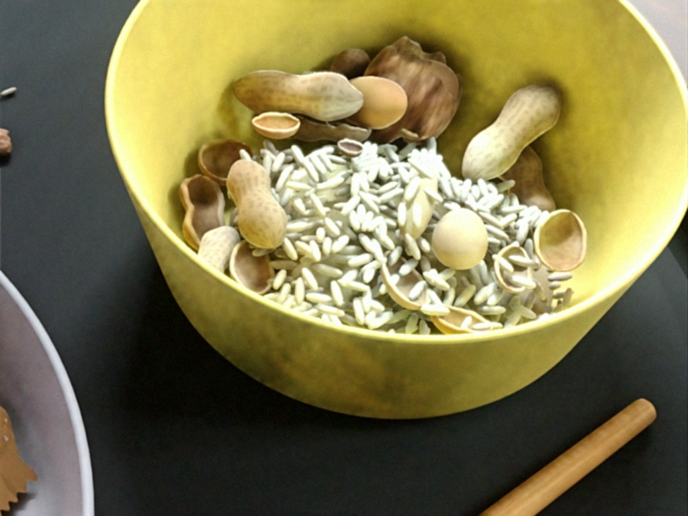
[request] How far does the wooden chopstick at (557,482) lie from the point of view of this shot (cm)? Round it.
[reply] It's about 31 centimeters away.
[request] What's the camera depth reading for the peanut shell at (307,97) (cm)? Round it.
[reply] Roughly 35 centimeters from the viewpoint.
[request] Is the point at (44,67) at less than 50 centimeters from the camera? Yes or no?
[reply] Yes
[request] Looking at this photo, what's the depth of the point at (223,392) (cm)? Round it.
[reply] 32 centimeters or so.
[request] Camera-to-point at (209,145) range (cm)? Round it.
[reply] Maybe 35 centimeters.
